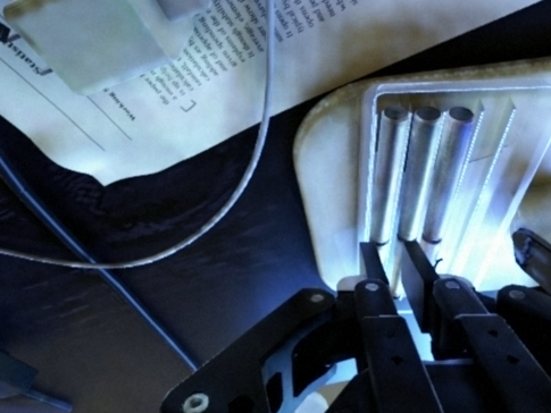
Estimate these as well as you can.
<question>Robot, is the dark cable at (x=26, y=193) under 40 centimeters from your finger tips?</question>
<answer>yes</answer>
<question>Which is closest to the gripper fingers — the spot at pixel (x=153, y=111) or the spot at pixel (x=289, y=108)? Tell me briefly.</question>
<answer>The spot at pixel (x=289, y=108).</answer>
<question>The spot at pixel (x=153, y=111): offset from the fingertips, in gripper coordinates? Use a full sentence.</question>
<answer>It's 10.2 centimeters to the left, 6.7 centimeters up and 0.5 centimeters forward.</answer>
